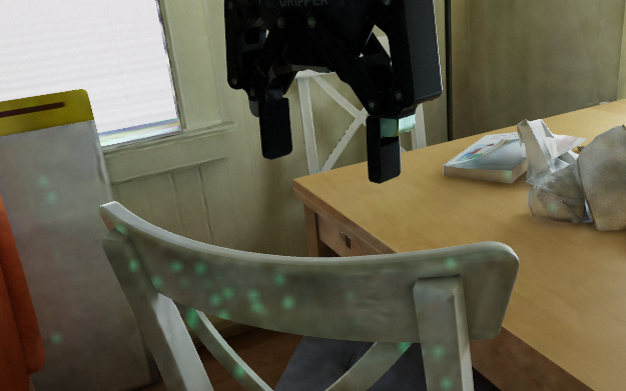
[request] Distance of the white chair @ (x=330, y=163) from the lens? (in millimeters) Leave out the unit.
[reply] 1800
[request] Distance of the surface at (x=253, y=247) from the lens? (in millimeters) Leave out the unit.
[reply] 1939
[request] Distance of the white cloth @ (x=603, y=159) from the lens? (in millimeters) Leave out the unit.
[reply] 840
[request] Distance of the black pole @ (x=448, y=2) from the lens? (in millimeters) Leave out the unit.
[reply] 1761
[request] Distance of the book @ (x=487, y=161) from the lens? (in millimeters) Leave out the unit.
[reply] 1080
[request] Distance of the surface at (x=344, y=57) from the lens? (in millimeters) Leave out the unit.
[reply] 318
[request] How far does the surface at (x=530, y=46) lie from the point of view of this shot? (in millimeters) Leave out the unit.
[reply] 1797
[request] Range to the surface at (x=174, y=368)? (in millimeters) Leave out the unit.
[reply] 683
